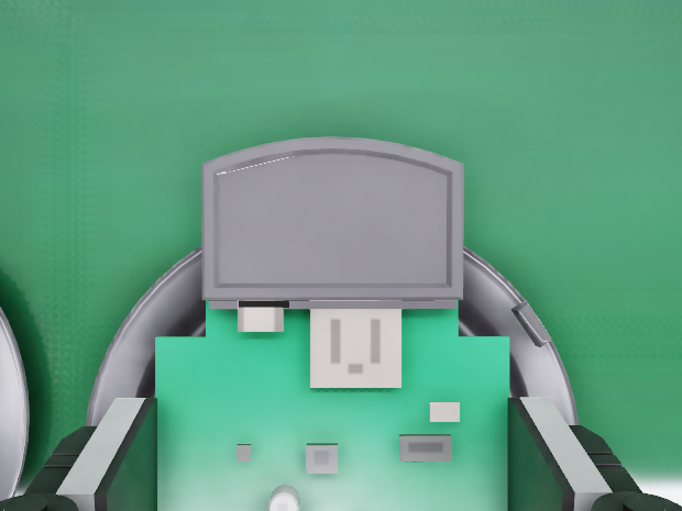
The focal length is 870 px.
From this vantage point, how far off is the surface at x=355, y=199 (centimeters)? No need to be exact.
15 cm

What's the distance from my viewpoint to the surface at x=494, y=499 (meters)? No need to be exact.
0.15 m

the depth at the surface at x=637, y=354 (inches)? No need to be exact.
7 in

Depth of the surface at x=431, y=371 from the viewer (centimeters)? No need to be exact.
15 cm

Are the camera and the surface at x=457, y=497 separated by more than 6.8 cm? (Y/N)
Y

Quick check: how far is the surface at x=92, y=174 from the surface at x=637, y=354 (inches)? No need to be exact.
5 in

